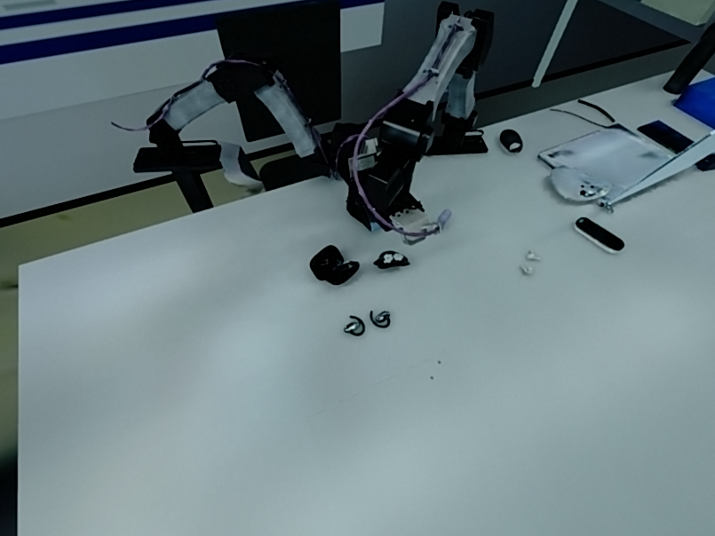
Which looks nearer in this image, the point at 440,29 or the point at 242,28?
the point at 440,29

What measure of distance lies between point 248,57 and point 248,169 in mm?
387

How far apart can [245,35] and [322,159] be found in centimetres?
61.0

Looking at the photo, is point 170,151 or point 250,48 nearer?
point 170,151

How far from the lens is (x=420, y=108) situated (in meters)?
0.556

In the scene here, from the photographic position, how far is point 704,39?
3.766ft

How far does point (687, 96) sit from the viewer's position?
1.184 metres

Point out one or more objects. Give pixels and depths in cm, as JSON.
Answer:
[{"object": "silvery rounded plate", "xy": [595, 188], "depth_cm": 90.2}, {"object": "black oblong gadget", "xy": [613, 246], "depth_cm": 81.9}, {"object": "open black earbud case", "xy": [324, 270], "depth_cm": 73.4}, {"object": "silver laptop", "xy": [629, 163], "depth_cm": 100.2}, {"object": "flat black rectangle", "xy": [667, 139], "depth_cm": 108.9}, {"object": "black cylinder", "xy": [693, 63], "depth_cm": 119.3}]

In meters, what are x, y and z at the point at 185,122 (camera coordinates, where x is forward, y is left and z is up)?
(0.831, 0.424, 0.357)

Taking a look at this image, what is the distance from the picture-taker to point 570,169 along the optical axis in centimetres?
94.8

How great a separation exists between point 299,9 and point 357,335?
1085 mm

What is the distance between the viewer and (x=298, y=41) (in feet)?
3.886

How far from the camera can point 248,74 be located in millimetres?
686

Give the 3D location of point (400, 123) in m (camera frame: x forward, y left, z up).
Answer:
(0.557, -0.068, 0.234)

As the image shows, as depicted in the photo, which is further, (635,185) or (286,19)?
(286,19)

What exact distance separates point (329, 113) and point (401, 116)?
39.24 inches

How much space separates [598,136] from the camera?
107.5 cm

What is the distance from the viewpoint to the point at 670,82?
1263 millimetres
